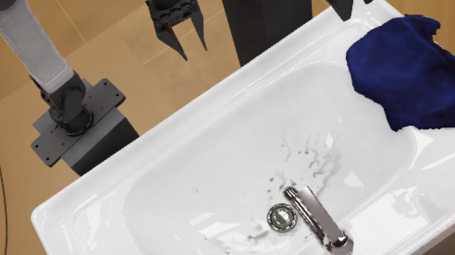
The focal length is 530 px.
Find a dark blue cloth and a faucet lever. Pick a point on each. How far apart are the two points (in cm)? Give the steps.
Dark blue cloth: at (406, 60), depth ≈ 91.9 cm
Faucet lever: at (334, 235), depth ≈ 68.1 cm
Difference in the image plane ≈ 32.9 cm
Depth difference = 91.9 - 68.1 = 23.8 cm
Straight-line distance = √(difference in the image plane² + depth difference²) = √(32.9² + 23.8²) = 40.6 cm
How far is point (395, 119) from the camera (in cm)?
89.5
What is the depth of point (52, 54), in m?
0.845
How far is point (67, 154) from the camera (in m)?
0.999
